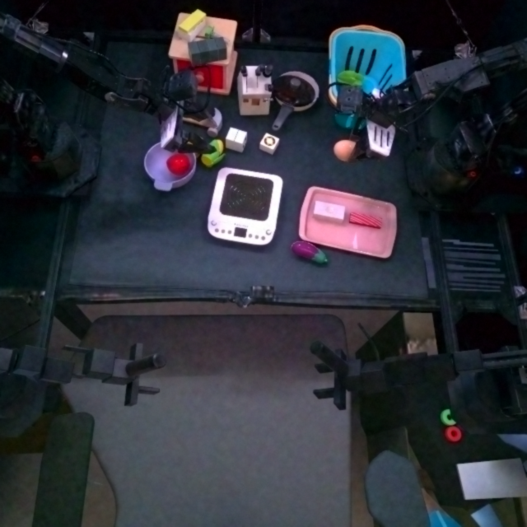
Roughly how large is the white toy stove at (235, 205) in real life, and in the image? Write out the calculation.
Real size ~ 15.5 cm
Edge pixels: (211, 201), (278, 212)
Apparent size = sqrt((278 - 211)**2 + (212 - 201)**2) = 68 px
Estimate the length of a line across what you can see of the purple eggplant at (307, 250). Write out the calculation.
Real size ~ 7.8 cm
Edge pixels: (292, 244), (325, 257)
Apparent size = sqrt((325 - 292)**2 + (257 - 244)**2) = 35 px
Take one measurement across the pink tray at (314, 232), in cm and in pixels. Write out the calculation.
Real size ~ 22.9 cm
Edge pixels: (300, 211), (395, 232)
Apparent size = sqrt((395 - 300)**2 + (232 - 211)**2) = 97 px
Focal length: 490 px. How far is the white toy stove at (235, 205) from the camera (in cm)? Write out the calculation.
Distance from the camera = focal length * real size / apparent size = 490 * 15.5 / 68 = 111.7 cm
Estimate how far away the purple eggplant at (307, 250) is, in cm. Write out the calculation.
Distance from the camera = focal length * real size / apparent size = 490 * 7.8 / 35 = 109.2 cm
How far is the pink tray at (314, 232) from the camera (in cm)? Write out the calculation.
Distance from the camera = focal length * real size / apparent size = 490 * 22.9 / 97 = 115.7 cm
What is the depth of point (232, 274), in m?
1.089
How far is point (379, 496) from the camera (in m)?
1.084
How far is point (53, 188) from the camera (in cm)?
109.6
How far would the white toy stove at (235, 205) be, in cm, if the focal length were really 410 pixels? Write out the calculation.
Distance from the camera = focal length * real size / apparent size = 410 * 15.5 / 68 = 93.5 cm
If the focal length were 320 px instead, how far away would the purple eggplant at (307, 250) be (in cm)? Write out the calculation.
Distance from the camera = focal length * real size / apparent size = 320 * 7.8 / 35 = 71.3 cm
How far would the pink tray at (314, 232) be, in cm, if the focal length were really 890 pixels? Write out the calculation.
Distance from the camera = focal length * real size / apparent size = 890 * 22.9 / 97 = 210.1 cm
